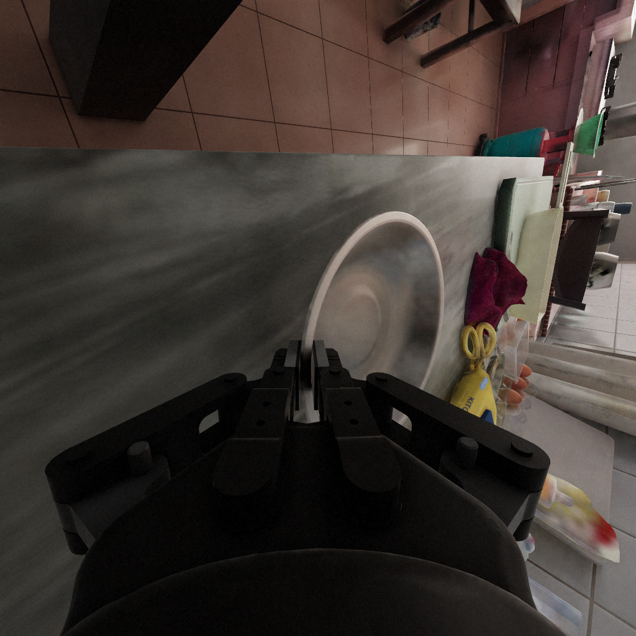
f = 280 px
Can you tell how far the cream container @ (534, 225) is from the camera? Answer in mm. -> 540
please estimate depth for the yellow scissors @ (478, 350)
Answer in mm. -> 506
I'm trying to figure out how much farther back the dark wooden furniture @ (499, 9) is than the maroon cloth @ (490, 297). Any idea? Answer in mm. -> 709
What margin of depth does the spot at (456, 328) have over the spot at (0, 469)? Answer in mm. -> 355
Identify the one closer to the camera: the spot at (231, 63) or the spot at (2, 459). -> spot at (2, 459)
Checking: how far is the spot at (160, 369) from my camera right now? Answer in mm. -> 149
Estimate depth: the spot at (448, 442). Answer in mm. -> 83
